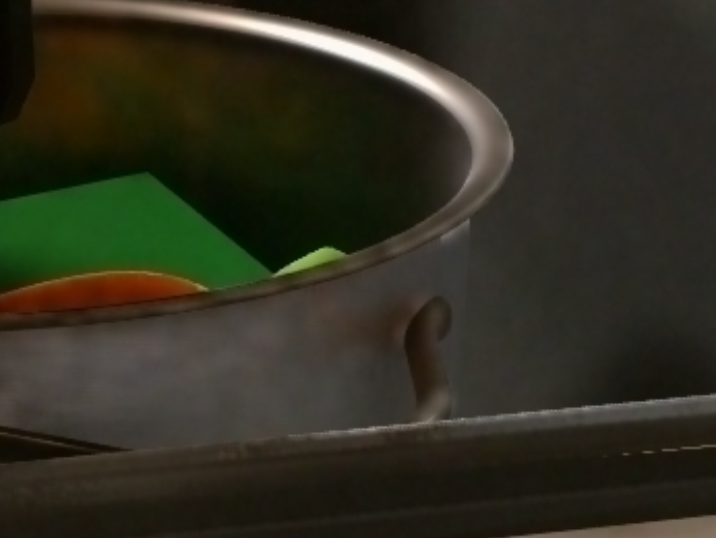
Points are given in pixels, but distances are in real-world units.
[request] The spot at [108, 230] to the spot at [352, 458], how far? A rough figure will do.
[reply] 15 cm
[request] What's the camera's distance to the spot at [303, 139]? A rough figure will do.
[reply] 42 cm
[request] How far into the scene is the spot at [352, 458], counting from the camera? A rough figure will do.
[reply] 27 cm
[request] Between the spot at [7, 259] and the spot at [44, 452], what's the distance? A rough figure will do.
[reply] 8 cm
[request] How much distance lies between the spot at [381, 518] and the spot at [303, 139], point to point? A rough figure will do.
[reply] 16 cm
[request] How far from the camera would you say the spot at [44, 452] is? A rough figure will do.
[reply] 33 cm
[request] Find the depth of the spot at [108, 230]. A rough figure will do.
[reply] 42 cm
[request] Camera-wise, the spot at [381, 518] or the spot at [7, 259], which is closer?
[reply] the spot at [381, 518]
